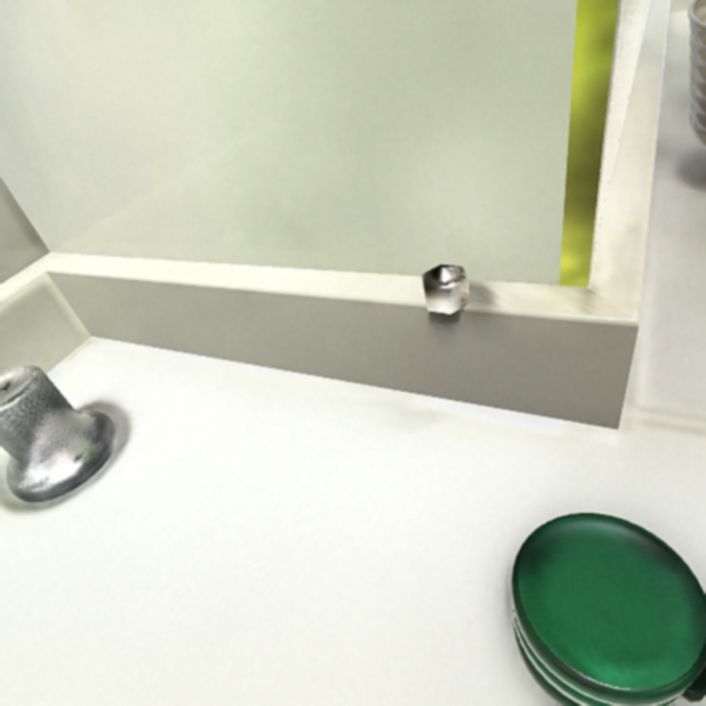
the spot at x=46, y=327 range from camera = 235 mm
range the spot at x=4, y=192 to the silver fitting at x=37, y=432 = 126 mm
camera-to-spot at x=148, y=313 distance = 219 mm
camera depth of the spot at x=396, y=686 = 110 mm
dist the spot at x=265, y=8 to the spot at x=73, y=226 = 146 mm
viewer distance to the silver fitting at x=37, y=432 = 168 mm
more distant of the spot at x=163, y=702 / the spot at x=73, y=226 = The spot at x=73, y=226
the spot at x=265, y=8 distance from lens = 125 mm
